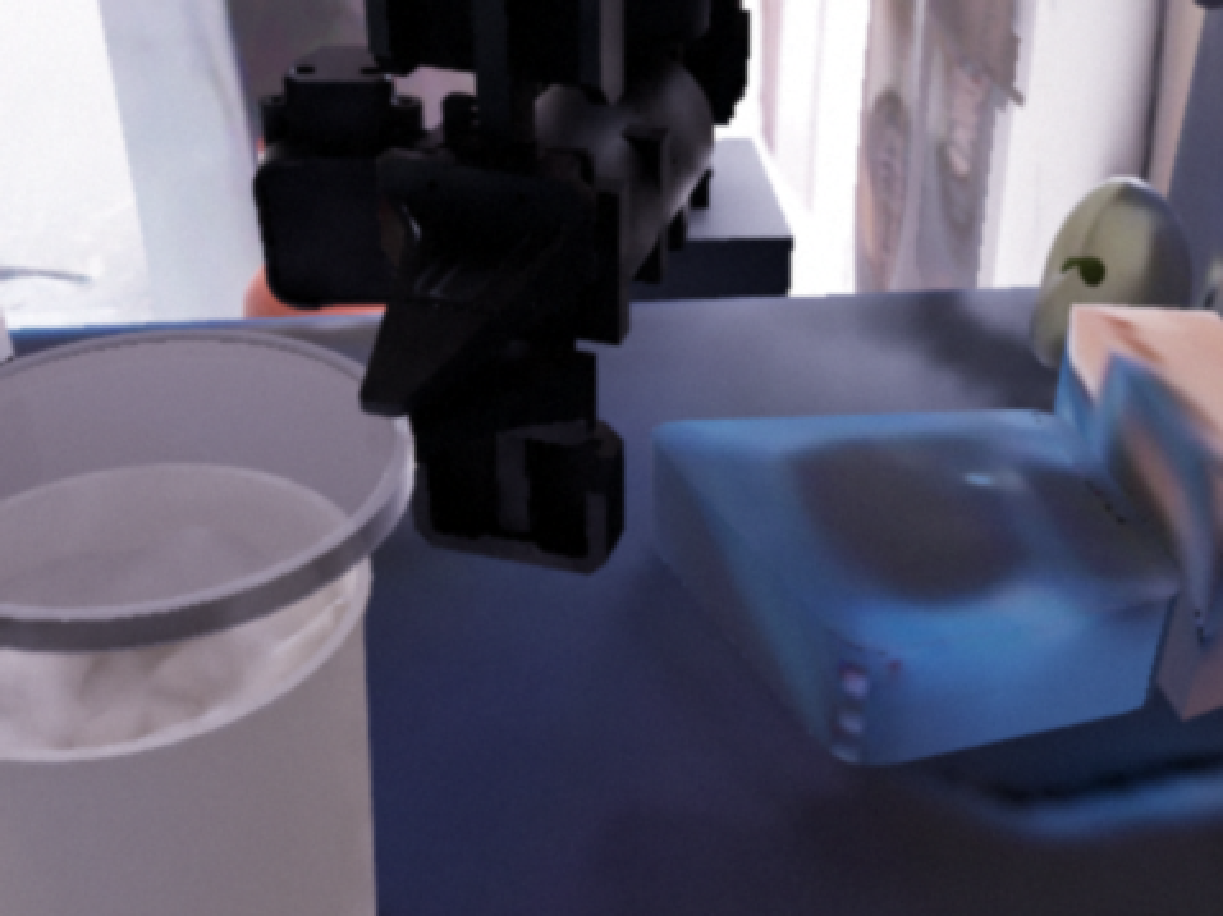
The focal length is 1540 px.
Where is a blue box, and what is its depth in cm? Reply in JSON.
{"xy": [981, 625], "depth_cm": 51.3}
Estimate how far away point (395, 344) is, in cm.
37.2
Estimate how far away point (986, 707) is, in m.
0.53
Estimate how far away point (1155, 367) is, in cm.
57.8
